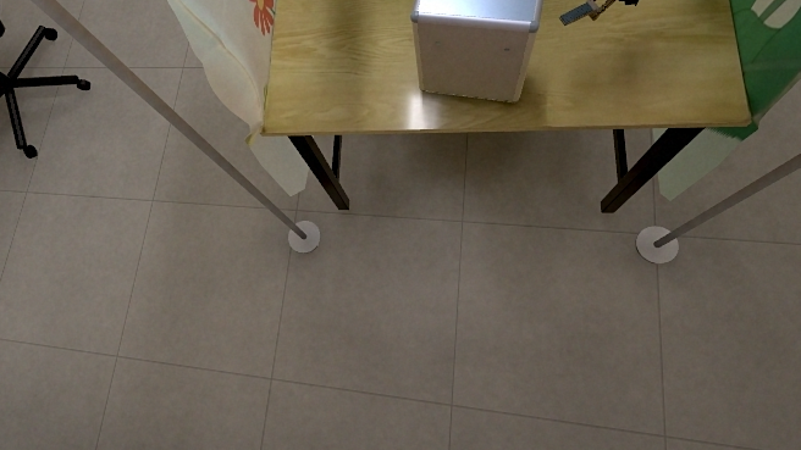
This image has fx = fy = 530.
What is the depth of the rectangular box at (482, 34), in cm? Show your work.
Real size: about 20.8 cm
Endpoints: (412, 26), (534, 41)
Size in the image = sqrt((534 - 412)^2 + (41 - 26)^2) = 123 px
Depth = focal length * real size / size in the image = 530 * 20.8 / 123 = 89.6 cm
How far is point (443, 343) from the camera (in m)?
1.72
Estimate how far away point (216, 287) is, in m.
1.94
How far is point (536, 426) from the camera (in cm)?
159.6
